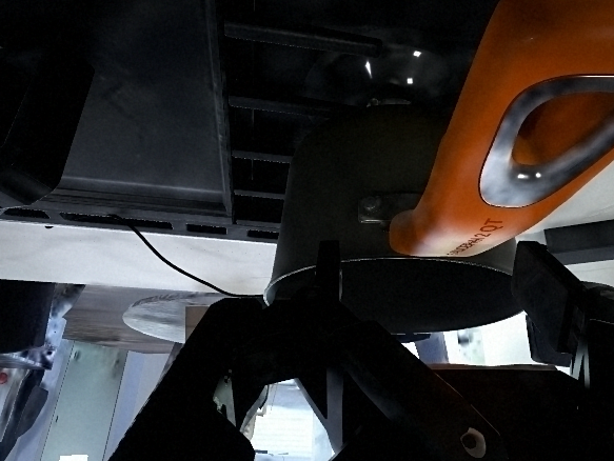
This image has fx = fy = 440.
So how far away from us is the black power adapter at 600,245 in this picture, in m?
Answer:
Looking through the camera, the black power adapter at 600,245 is about 0.465 meters away.
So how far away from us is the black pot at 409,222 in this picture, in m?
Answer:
Looking through the camera, the black pot at 409,222 is about 0.139 meters away.
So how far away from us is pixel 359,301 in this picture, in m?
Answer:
Looking through the camera, pixel 359,301 is about 0.368 meters away.
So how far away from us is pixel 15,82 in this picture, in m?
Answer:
Looking through the camera, pixel 15,82 is about 0.247 meters away.
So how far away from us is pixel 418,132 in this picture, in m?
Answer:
Looking through the camera, pixel 418,132 is about 0.254 meters away.
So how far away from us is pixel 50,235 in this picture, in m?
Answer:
Looking through the camera, pixel 50,235 is about 0.588 meters away.
